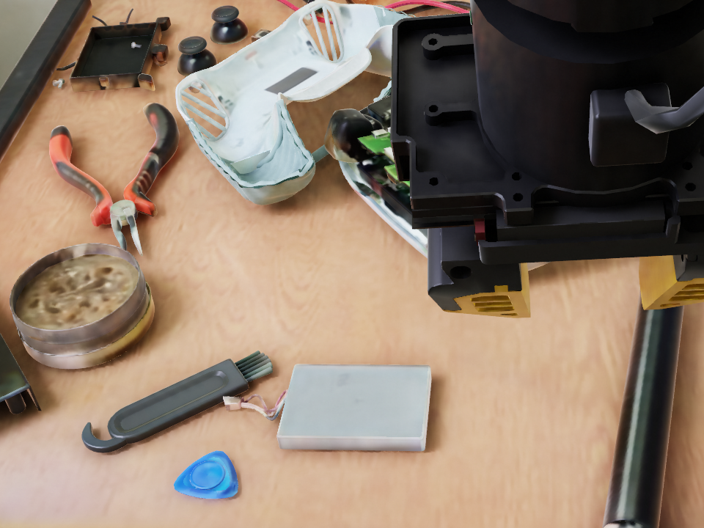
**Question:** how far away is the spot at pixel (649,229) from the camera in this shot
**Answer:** about 26.8 centimetres

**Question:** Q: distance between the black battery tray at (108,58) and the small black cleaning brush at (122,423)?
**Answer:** about 32.4 centimetres

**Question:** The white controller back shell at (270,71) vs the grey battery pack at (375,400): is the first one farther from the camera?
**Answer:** yes

